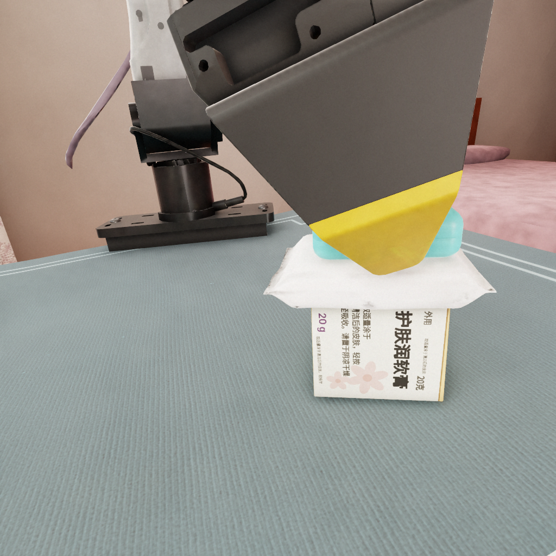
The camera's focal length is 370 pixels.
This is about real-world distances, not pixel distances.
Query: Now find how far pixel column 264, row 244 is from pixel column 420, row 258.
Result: approximately 282 mm
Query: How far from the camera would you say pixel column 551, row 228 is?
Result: approximately 1321 mm
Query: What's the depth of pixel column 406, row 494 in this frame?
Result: approximately 114 mm
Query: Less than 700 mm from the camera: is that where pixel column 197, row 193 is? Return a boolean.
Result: true
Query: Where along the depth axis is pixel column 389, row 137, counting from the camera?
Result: approximately 79 mm
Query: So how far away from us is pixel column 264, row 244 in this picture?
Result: approximately 384 mm
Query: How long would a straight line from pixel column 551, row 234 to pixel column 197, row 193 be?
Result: approximately 1425 mm
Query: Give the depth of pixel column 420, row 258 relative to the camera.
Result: approximately 110 mm
